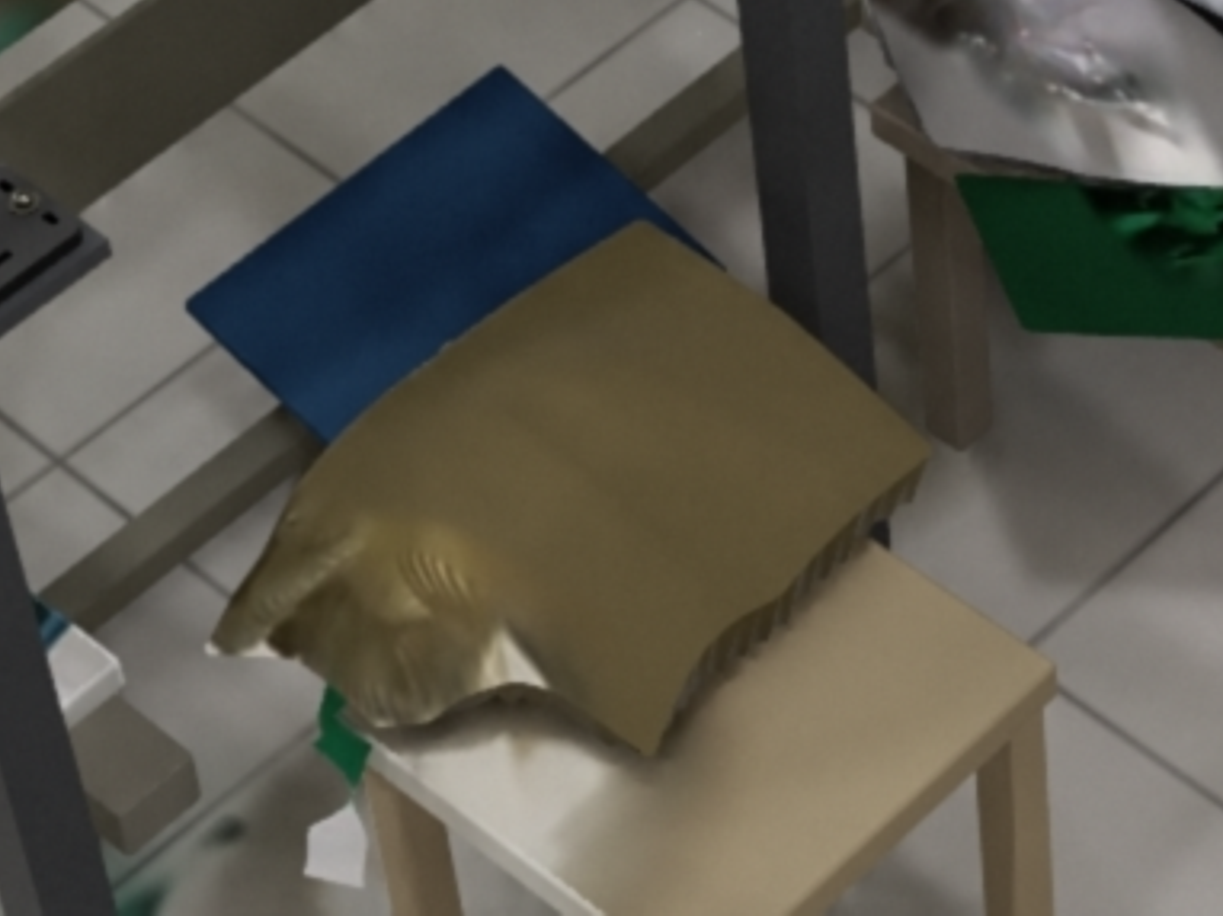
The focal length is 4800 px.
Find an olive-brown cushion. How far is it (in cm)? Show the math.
Pixel: (712, 485)
Endpoints: (368, 718), (784, 313)
Span in pixels = √((784 - 368)² + (718 - 313)²) = 581 px
Real span ≈ 35.0 cm
Distance = focal length · real span / span in pixels = 4800 · 35.0 / 581 = 289.2 cm
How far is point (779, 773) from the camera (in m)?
2.65
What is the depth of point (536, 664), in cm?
264.8
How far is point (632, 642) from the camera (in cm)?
264.5
